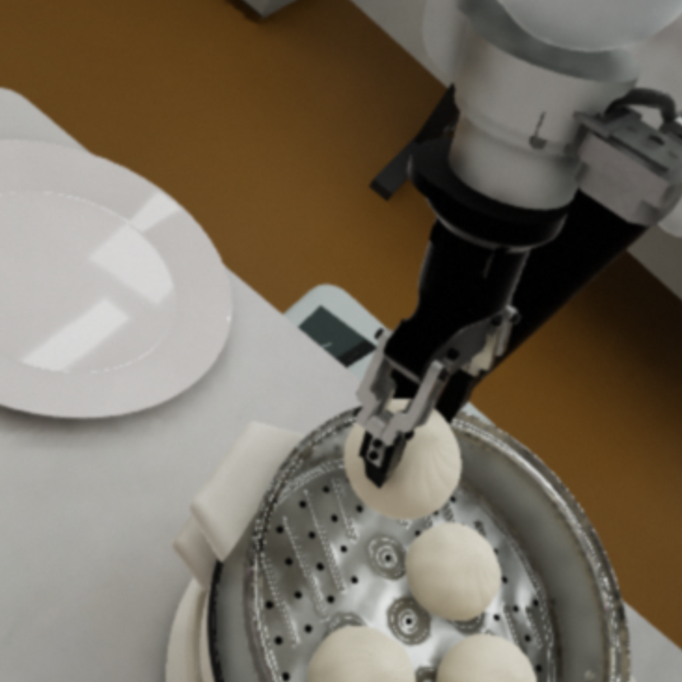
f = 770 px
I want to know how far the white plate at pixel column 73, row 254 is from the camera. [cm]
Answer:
78.9
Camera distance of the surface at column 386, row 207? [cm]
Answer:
228.3
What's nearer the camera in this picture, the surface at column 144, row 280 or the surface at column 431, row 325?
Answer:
surface at column 431, row 325
